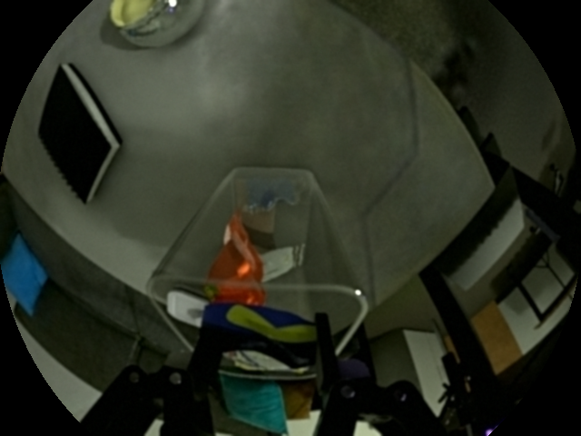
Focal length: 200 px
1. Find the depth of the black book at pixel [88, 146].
14.6 centimeters
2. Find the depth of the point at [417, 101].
15.8 centimeters
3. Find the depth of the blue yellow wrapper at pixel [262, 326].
8.1 centimeters
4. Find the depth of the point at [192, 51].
13.0 centimeters
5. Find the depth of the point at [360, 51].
13.5 centimeters
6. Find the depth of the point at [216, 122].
17.3 centimeters
